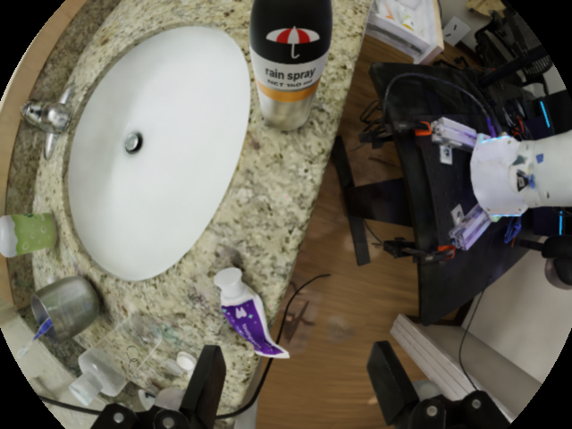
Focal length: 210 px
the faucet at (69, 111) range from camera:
16.0 centimetres
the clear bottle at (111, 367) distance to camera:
12.2 centimetres
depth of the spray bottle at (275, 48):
9.0 centimetres
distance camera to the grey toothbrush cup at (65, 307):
15.1 centimetres
